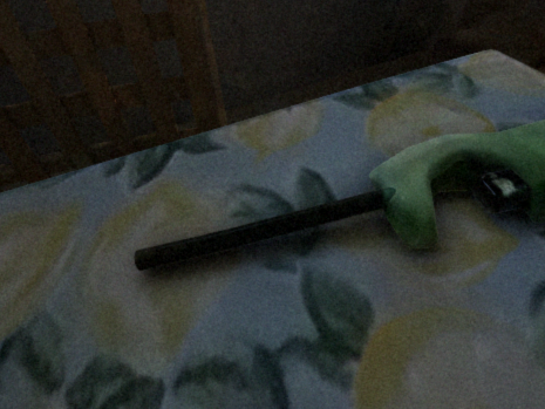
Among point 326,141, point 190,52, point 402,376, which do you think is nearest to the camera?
point 402,376

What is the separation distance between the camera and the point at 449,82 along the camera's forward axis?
23.7 cm

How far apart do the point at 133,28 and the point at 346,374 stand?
0.348 m

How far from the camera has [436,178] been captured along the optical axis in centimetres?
17.1

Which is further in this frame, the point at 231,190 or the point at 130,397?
the point at 231,190

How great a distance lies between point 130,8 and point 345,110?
9.40 inches

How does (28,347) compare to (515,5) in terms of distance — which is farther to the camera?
(515,5)

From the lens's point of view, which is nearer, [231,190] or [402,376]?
[402,376]

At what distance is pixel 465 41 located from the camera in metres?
0.823

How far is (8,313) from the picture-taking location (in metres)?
0.156

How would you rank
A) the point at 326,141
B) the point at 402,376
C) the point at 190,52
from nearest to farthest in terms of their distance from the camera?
the point at 402,376
the point at 326,141
the point at 190,52

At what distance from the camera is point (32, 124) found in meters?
0.389

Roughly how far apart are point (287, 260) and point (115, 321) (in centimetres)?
7.4

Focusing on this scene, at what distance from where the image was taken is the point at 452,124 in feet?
0.680

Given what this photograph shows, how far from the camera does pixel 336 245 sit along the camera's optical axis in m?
0.161

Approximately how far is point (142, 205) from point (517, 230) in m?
0.186

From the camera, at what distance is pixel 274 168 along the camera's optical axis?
0.645 feet

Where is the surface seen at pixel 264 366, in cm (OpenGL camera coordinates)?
(-0.2, -5.8, -13.2)

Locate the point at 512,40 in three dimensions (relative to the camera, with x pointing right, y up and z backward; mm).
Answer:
(622, 426, -810)

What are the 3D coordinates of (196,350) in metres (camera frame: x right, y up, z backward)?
(-0.028, -0.054, -0.138)

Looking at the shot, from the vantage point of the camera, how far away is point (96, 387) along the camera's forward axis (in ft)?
0.441

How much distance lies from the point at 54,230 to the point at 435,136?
0.216m

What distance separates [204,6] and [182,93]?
93mm
